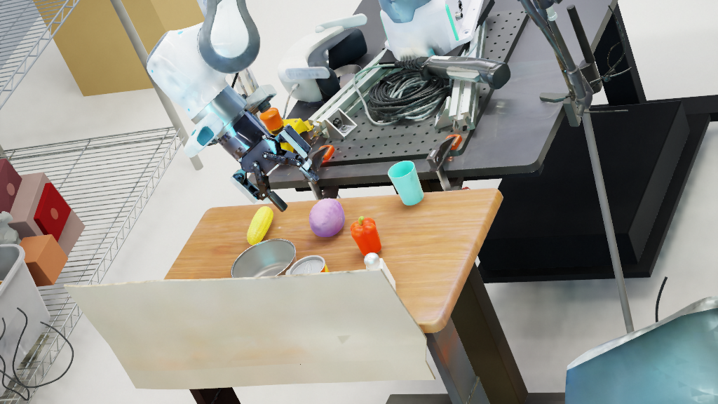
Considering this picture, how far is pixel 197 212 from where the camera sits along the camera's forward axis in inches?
194.49

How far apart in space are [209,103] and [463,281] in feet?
1.684

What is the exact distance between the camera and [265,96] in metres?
3.140

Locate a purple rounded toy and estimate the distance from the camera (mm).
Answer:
(321, 217), 3190 mm

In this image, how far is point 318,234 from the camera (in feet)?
10.527

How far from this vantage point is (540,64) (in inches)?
135.99

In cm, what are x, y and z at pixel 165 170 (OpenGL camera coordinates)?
(-51.7, 8.5, -494.8)

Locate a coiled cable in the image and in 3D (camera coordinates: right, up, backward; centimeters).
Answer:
(415,84), at (10.7, 22.2, -349.5)

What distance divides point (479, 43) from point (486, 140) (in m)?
0.279

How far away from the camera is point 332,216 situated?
3.193 meters

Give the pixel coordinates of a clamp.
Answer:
(440, 153)

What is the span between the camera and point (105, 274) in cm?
485.8

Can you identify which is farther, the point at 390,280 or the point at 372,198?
the point at 372,198

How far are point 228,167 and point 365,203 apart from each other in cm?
183.9

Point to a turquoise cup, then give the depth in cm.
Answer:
(404, 176), 316.7 cm

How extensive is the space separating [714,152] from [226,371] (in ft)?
5.386

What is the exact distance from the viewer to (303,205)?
10.942 ft

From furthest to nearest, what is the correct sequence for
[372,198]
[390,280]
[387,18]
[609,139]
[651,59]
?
1. [651,59]
2. [609,139]
3. [387,18]
4. [372,198]
5. [390,280]

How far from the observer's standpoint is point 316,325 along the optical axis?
117.03 inches

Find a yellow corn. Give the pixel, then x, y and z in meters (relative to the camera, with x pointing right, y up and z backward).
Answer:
(265, 216), at (-0.167, -0.026, -3.299)

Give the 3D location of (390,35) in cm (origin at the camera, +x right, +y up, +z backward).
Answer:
(5.9, 31.7, -352.4)

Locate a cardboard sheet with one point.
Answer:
(245, 325)

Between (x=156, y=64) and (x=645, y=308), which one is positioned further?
(x=645, y=308)
